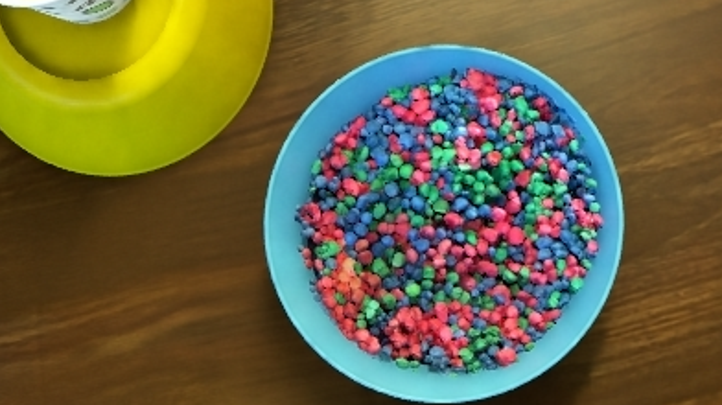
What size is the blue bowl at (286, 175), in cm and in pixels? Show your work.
Physical span ~ 17.6 cm
Edge pixels: (316, 351), (570, 96)
Span in the image = sqrt((570 - 316)**2 + (351 - 96)**2) = 360 px
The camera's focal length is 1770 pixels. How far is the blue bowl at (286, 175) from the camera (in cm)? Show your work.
Distance from the camera = focal length * physical span / span in the image = 1770 * 17.6 / 360 = 86.5 cm
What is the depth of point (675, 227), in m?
0.913
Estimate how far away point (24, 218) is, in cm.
96.0
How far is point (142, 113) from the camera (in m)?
0.903
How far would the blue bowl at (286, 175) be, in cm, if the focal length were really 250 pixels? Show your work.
Distance from the camera = focal length * physical span / span in the image = 250 * 17.6 / 360 = 12.2 cm
